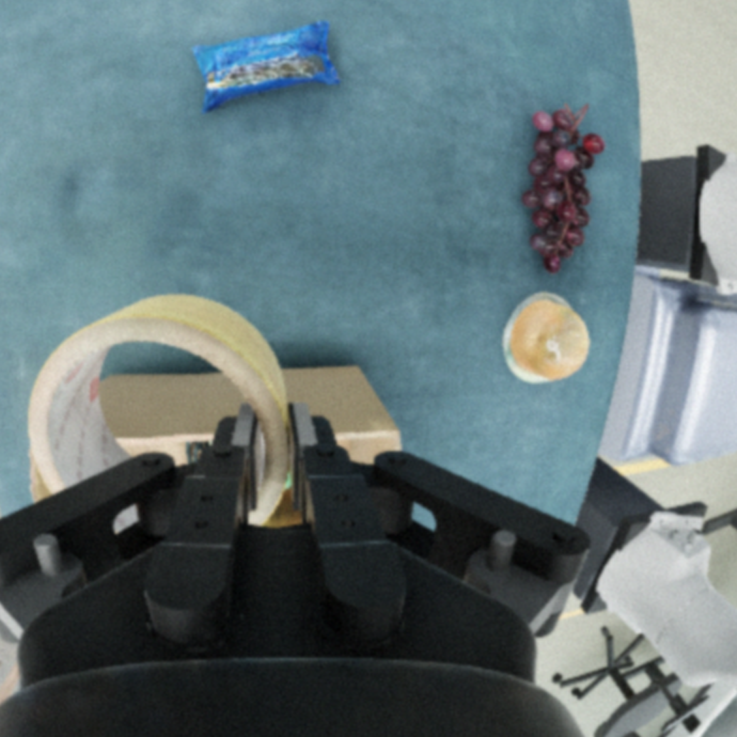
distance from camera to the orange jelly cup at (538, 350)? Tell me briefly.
About 39.9 cm.

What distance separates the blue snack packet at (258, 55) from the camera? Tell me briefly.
It's 28.6 cm away.

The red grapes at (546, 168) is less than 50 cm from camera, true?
Yep.

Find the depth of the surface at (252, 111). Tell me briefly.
Close to 33.1 cm.

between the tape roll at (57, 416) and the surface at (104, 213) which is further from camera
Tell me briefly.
I'd go with the surface at (104, 213).

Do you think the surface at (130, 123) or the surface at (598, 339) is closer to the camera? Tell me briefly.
The surface at (130, 123) sits closer.

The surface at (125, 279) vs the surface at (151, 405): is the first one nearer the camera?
Nope.

